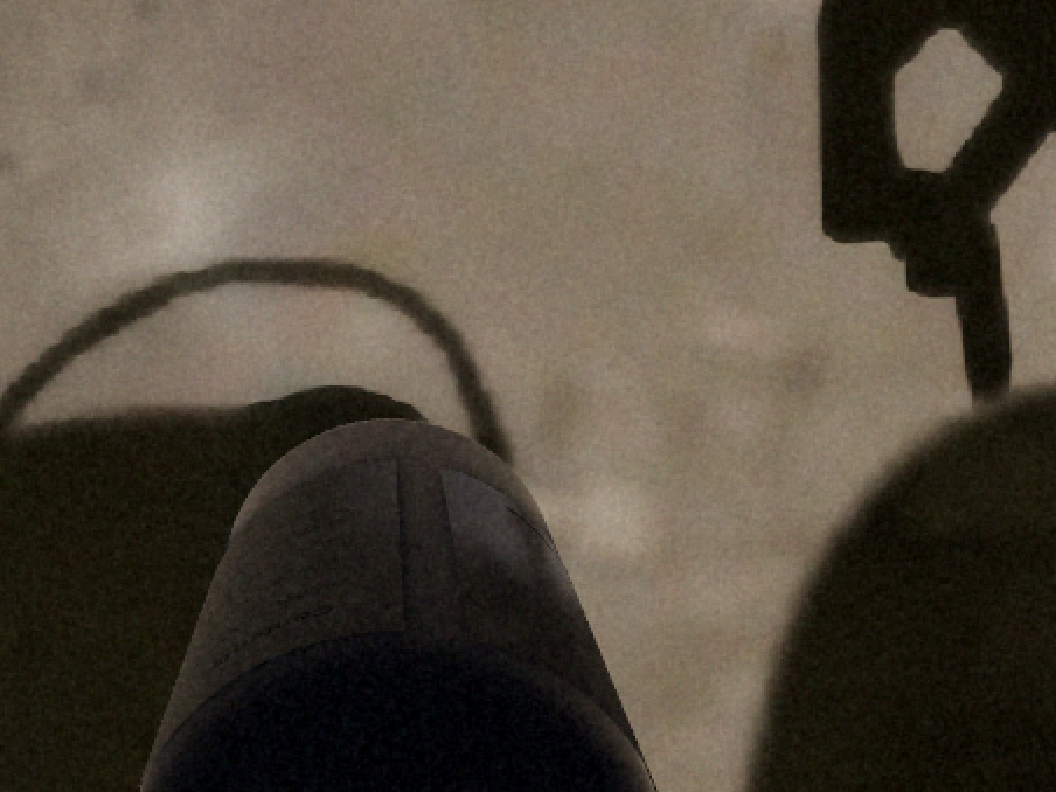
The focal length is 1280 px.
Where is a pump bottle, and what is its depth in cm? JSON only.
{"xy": [456, 674], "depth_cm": 15.0}
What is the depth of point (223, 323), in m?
0.320
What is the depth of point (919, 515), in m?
0.326
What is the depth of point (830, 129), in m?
0.308
